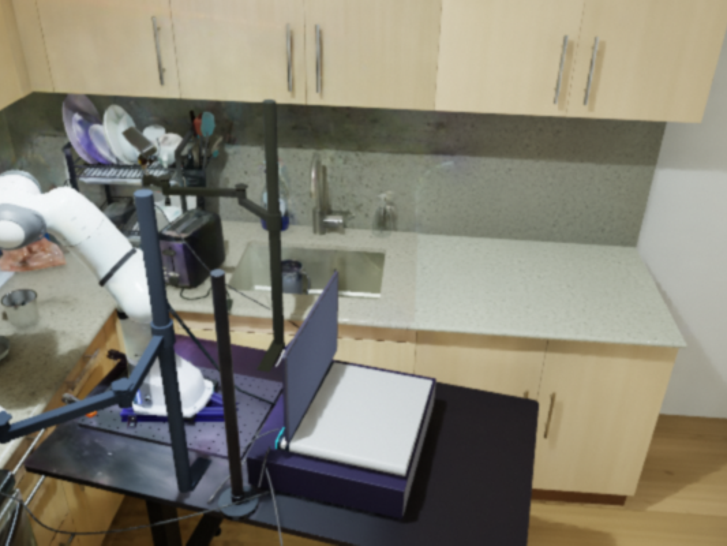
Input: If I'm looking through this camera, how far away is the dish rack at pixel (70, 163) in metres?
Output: 2.41 m
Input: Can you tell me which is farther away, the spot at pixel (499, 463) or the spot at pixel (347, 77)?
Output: The spot at pixel (347, 77)
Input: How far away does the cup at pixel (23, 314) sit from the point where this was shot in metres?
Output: 2.16 m
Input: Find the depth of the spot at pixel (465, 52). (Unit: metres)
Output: 2.13 m
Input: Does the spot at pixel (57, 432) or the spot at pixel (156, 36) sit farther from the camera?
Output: The spot at pixel (156, 36)
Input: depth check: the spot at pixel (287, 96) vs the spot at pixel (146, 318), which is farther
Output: The spot at pixel (287, 96)
